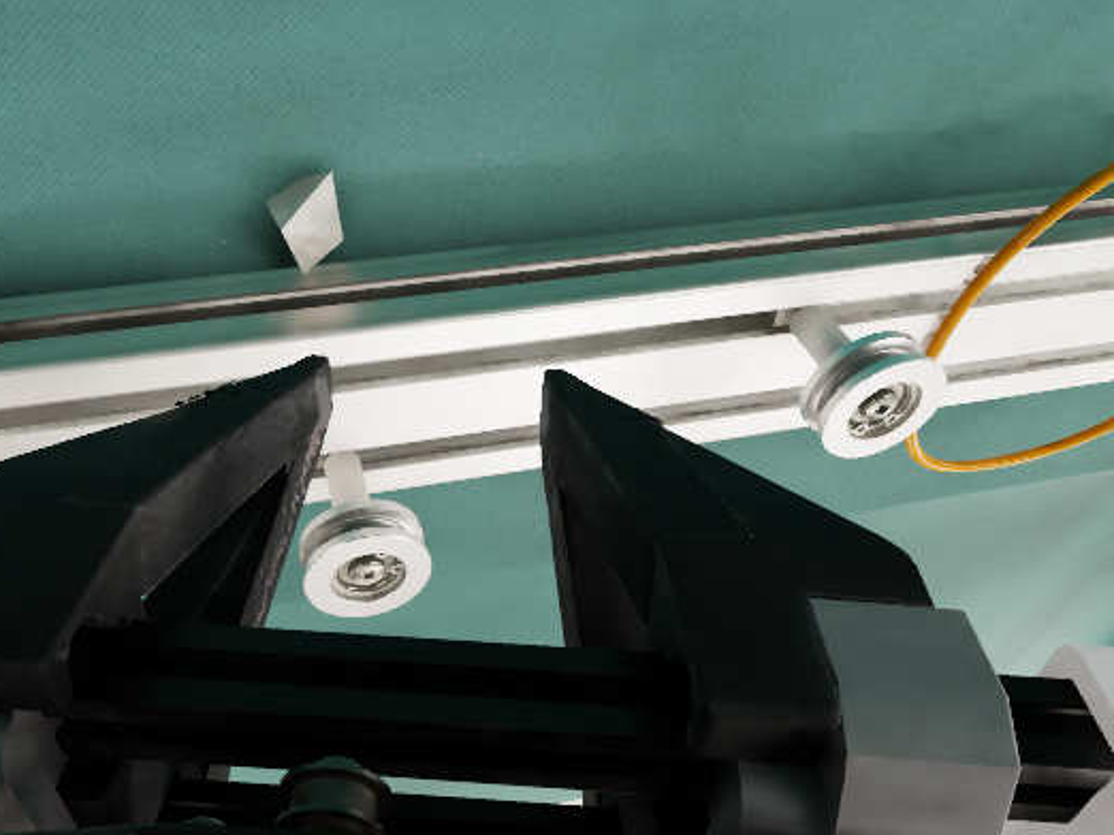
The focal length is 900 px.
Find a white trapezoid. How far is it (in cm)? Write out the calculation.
Location: (308, 231)
Edge pixels: (296, 181), (330, 250)
Apparent size = sqrt((330 - 296)^2 + (250 - 181)^2) = 77 px
Physical size ≈ 2.0 cm
Depth = focal length * physical size / apparent size = 900 * 2.0 / 77 = 23.4 cm
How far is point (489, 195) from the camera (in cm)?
23.2
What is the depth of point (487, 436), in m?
0.26
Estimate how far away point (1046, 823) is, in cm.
9.0
